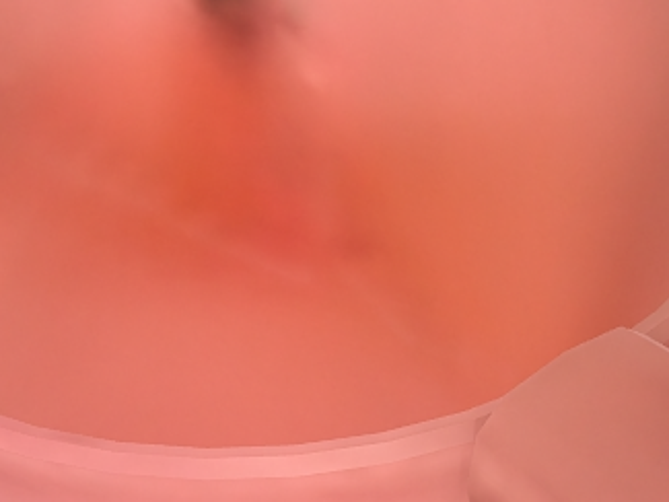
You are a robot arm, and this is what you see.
The camera is separated from the pink mug @ <95, 163> by 5.5 in.
For the spot at pixel <383, 81> versus the spot at pixel <637, 173>, closer to the camera is the spot at pixel <637, 173>.
The spot at pixel <569, 149> lies at a distance from the pink mug @ <95, 163> of about 2.2 in.
The z-distance from the camera to the spot at pixel <295, 418> is 7.0 in.
The depth of the spot at pixel <291, 194> is 6.0 in.
